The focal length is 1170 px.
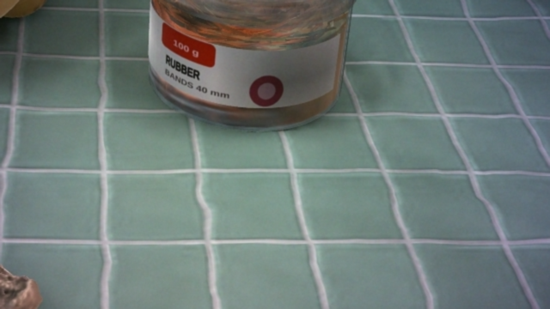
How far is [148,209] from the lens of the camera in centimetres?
44.3

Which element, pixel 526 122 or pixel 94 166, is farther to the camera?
pixel 526 122

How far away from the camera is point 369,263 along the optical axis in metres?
0.428

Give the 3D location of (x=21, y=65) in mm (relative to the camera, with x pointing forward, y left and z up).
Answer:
(524, 114, 40)

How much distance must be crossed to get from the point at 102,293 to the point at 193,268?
0.035 m

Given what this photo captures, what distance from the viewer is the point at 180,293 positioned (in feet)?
1.327

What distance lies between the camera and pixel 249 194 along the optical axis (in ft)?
1.498

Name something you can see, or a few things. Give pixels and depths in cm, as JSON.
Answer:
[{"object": "clear round plastic container", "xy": [267, 98], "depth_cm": 48.6}]

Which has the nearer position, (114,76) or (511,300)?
(511,300)

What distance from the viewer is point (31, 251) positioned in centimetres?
41.5

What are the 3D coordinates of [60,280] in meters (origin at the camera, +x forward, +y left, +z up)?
(0.404, 0.074, -0.044)

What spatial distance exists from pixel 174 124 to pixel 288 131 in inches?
1.91

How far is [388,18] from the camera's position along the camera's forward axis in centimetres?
59.4

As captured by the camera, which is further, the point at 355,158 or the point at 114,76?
the point at 114,76

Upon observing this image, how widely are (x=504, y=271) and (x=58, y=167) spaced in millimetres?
178

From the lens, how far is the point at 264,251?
42.8 centimetres

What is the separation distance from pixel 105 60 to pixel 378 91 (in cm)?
12.6

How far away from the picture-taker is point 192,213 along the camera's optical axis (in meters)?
0.443
